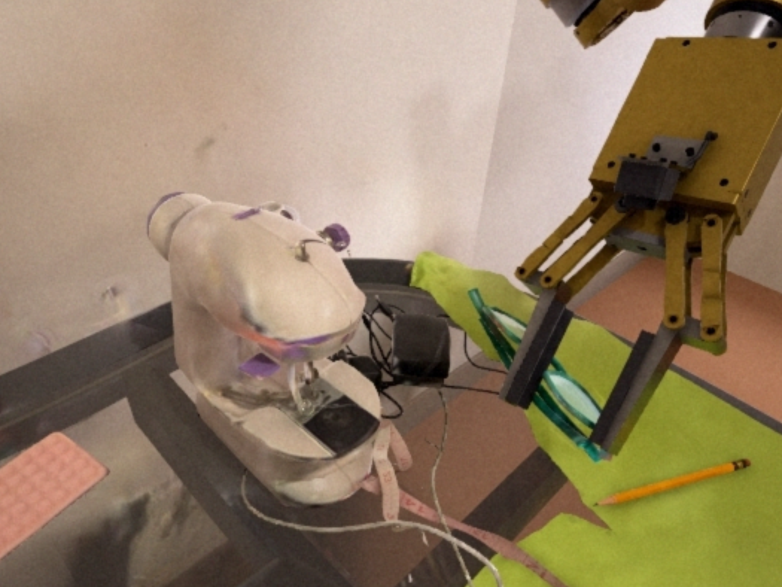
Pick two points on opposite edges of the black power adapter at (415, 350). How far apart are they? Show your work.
Actual span ≈ 5.0 cm
Edges: (391, 349), (449, 352)
Span in pixels = √((449 - 391)² + (352 - 349)²) = 58 px
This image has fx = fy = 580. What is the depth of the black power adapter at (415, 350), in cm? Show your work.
Distance = focal length · actual span / span in pixels = 580 · 5.0 / 58 = 50.0 cm
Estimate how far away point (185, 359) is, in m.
0.421
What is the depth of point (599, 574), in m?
0.387
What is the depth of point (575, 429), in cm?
35.2
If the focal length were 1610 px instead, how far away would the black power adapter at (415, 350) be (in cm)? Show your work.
Distance = focal length · actual span / span in pixels = 1610 · 5.0 / 58 = 138.8 cm
